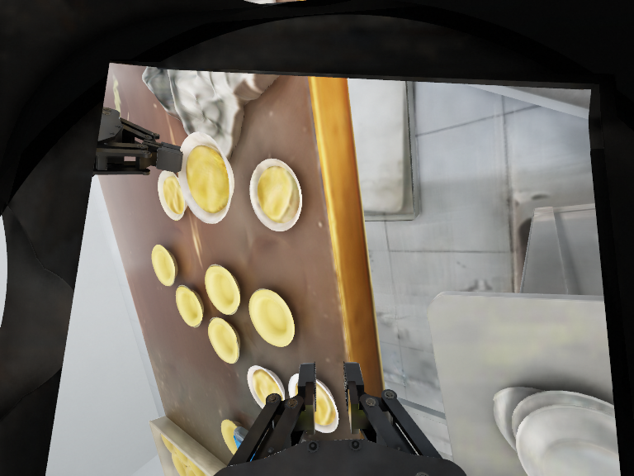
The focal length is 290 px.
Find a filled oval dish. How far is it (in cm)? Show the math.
Pixel: (213, 201)
Endpoints: (194, 132), (217, 222)
Span in pixels = sqrt((217 - 194)^2 + (222 - 132)^2) = 93 px
Real span ≈ 7.4 cm
Distance from the camera = focal length * real span / span in pixels = 290 * 7.4 / 93 = 23.1 cm
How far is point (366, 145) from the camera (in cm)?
110.1
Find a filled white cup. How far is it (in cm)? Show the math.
Pixel: (277, 197)
Endpoints: (276, 158), (276, 231)
Span in pixels = 231 - 158 = 73 px
Real span ≈ 7.5 cm
Distance from the camera = focal length * real span / span in pixels = 290 * 7.5 / 73 = 29.8 cm
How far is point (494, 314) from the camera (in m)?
0.215
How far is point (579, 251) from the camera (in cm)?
39.5
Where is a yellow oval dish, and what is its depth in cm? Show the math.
Pixel: (277, 322)
Endpoints: (260, 289), (283, 346)
Span in pixels = sqrt((283 - 260)^2 + (346 - 289)^2) = 61 px
Real span ≈ 7.4 cm
Distance from the camera = focal length * real span / span in pixels = 290 * 7.4 / 61 = 35.2 cm
